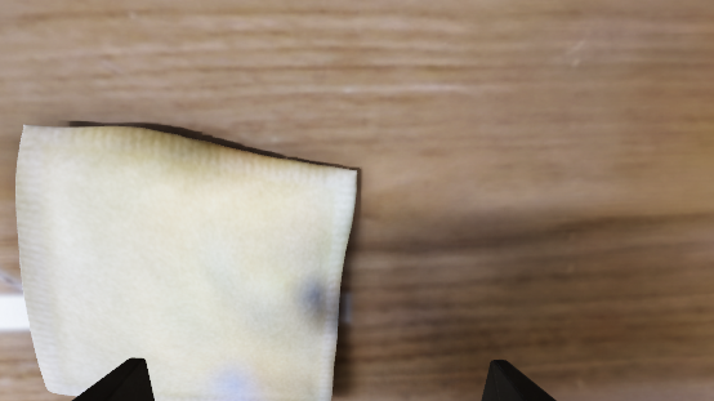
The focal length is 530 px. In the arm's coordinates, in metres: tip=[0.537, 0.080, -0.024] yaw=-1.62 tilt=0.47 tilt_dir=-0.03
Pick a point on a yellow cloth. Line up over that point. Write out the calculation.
Yellow cloth: pixel (177, 258)
Going straight down, the gripper lands at: (324, 311)
Gap right in the image ≈ -0.046 m
Gap up in the image ≈ 0.018 m
Image right, in the arm's axes = (cos(yaw), sin(yaw)) = (cos(-1.62), sin(-1.62)) = (-0.049, -0.999)
Image up, in the arm's axes = (-sin(yaw), cos(yaw)) = (0.999, -0.049)
Move = gap right × image right + gap up × image up = -0.046 × (-0.049, -0.999) + 0.018 × (0.999, -0.049) = (0.020, 0.045) m
Target = tip + move = (0.537, 0.080) + (0.020, 0.045) = (0.557, 0.125) m
Distance to move = √(0.020² + 0.045²) = 0.049 m
Already lined up (within 0.02 m)? 0.049 ≥ 0.02, so no
